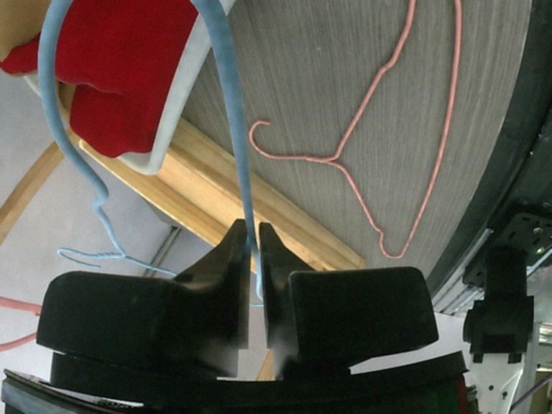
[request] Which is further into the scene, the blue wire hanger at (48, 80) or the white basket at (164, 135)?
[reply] I think the white basket.
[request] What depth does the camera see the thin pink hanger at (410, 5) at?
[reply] Depth: 0.149 m.
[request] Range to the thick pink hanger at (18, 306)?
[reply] Approximately 0.295 m.
